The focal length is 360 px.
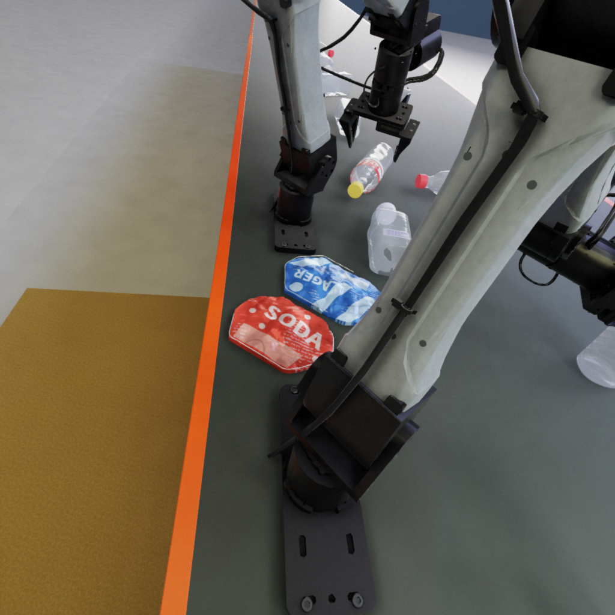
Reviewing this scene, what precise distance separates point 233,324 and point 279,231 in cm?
22.5

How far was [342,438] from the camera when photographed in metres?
0.259

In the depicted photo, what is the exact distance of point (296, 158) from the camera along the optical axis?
1.894ft

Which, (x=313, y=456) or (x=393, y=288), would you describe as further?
(x=313, y=456)

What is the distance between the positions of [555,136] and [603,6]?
4.7 centimetres

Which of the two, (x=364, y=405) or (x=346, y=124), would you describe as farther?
(x=346, y=124)

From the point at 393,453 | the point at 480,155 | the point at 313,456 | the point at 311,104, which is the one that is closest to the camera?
the point at 480,155

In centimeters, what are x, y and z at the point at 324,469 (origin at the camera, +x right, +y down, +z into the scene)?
(1.3, 12.5, 28.0)

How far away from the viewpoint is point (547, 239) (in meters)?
0.356

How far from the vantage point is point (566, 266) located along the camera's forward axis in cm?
42.5

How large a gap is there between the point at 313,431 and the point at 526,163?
0.228 m

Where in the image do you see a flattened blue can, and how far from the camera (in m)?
[306, 280], 0.538 m

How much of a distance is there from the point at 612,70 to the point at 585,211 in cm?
20.2

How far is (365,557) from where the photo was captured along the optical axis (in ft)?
0.978

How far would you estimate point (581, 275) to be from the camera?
1.390 ft

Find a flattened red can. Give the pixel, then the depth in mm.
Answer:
[281, 325], 458 mm

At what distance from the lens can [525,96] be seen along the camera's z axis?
0.154 meters

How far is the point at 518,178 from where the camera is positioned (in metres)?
0.171

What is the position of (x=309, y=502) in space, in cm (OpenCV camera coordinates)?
(0.1, 16.4, 30.7)

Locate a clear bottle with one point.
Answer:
[376,157]
